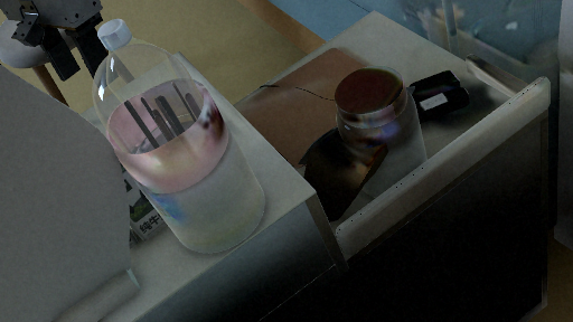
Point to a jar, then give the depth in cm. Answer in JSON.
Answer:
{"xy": [369, 124], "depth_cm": 74.1}

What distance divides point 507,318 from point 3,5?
103.2 centimetres

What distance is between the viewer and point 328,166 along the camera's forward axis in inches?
31.48

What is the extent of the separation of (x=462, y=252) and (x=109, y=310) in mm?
556

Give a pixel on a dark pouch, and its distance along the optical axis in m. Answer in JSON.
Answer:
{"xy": [321, 138], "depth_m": 0.830}

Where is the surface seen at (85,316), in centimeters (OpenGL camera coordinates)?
(-21.3, -16.5, -64.5)

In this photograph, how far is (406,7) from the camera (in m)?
1.227

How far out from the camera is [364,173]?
29.97 inches

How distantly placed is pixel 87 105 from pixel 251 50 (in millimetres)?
657

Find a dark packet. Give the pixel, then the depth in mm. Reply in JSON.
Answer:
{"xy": [348, 173], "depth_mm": 774}

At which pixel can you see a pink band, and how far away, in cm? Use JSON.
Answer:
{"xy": [181, 153], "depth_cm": 56.1}

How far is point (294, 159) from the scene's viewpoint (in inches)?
37.21

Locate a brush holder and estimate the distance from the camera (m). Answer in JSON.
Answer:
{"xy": [223, 219], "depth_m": 0.634}

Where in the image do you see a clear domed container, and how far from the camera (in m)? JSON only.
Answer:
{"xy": [138, 82], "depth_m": 0.526}

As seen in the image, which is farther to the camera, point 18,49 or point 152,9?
point 152,9

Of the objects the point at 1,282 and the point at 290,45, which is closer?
the point at 1,282

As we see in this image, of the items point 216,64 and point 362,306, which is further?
point 216,64

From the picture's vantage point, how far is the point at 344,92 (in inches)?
30.21

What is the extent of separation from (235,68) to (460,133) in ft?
4.539

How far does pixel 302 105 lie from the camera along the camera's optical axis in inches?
40.21

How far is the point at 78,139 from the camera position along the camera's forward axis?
0.547 metres

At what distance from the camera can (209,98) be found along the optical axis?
0.585 metres

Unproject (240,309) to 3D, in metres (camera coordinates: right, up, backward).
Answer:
(-0.056, -0.178, -0.729)
